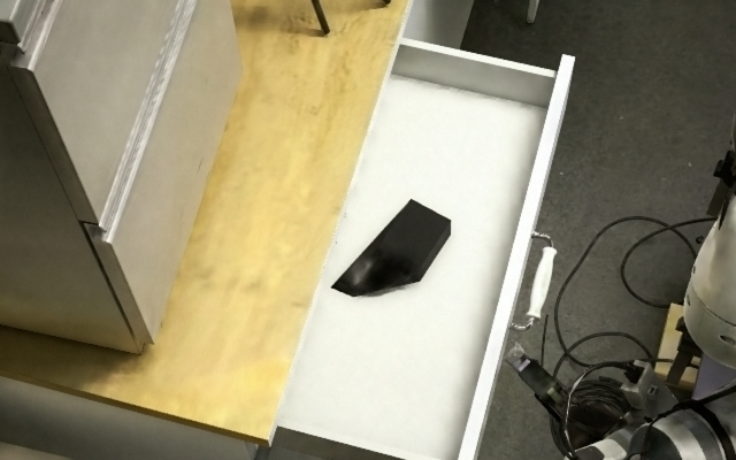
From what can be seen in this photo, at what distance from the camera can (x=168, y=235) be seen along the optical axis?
157.0cm

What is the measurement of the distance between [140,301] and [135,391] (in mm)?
163

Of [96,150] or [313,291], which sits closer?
[96,150]

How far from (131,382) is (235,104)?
39.0 cm

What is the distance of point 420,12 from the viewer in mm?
2137

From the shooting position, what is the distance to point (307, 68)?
1819 mm

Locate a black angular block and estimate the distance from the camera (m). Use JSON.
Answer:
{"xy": [393, 254], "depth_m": 1.801}

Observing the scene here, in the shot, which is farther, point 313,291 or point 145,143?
point 313,291

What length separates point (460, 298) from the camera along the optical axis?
71.60 inches

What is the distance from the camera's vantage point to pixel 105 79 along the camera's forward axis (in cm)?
126.8

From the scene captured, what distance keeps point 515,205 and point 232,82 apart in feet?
1.381

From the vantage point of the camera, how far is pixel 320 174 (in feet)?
5.742

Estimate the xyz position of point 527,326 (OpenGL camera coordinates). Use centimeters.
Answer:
(19.8, -11.9, -174.5)

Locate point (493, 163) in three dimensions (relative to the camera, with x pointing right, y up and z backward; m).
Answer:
(0.171, 0.090, -1.904)

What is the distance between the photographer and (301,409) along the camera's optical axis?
1758 millimetres

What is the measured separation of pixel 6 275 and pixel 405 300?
0.536m

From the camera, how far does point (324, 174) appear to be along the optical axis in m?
1.750

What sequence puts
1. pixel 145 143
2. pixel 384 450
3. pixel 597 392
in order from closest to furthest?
pixel 145 143 < pixel 384 450 < pixel 597 392
